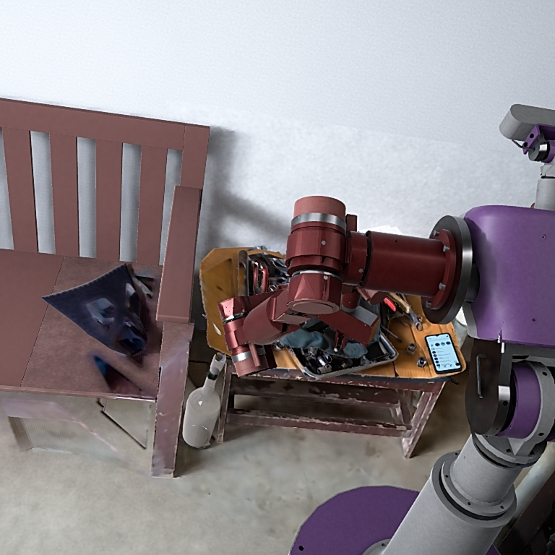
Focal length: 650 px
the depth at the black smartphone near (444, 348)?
about 1.95 metres
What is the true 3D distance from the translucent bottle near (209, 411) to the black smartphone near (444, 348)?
about 0.72 metres
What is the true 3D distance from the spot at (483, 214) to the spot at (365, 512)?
about 0.92 metres
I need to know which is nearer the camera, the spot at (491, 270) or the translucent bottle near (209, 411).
the spot at (491, 270)
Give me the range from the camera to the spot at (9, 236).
about 2.18 metres
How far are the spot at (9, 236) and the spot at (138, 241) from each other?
about 0.45 metres
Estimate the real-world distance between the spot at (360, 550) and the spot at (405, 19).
about 1.36 metres
